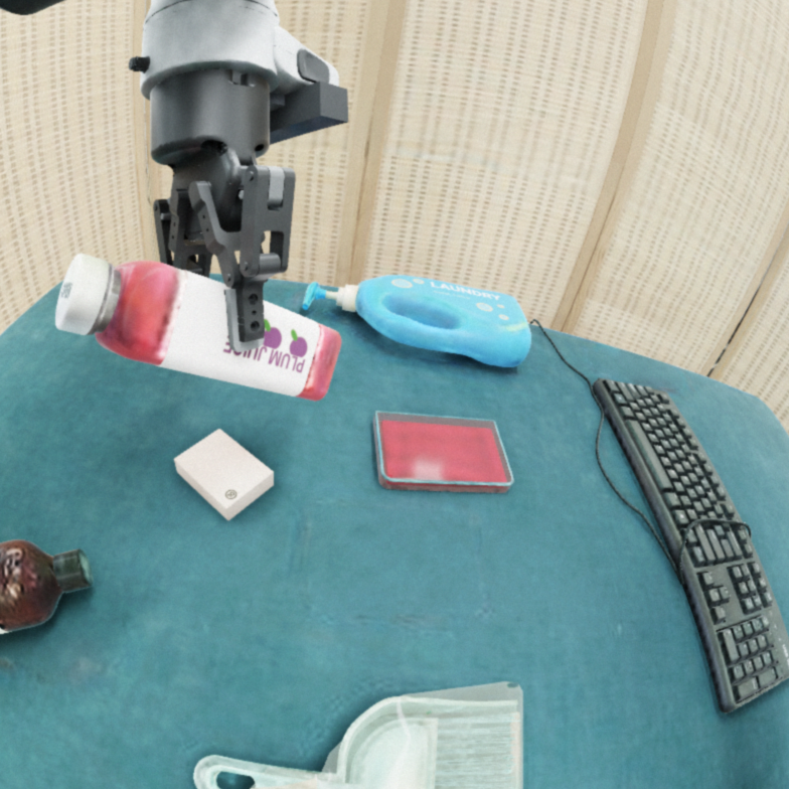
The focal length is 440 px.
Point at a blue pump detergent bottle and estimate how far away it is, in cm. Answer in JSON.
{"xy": [409, 314], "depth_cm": 53.9}
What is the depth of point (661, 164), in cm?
57.6
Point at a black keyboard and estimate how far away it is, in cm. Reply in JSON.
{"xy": [733, 633], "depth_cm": 26.1}
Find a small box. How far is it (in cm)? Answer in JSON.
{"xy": [225, 490], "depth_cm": 34.2}
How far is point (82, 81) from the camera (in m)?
0.551
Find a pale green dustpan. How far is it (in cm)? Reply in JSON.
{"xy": [435, 771], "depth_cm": 19.6}
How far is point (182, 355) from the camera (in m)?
0.231
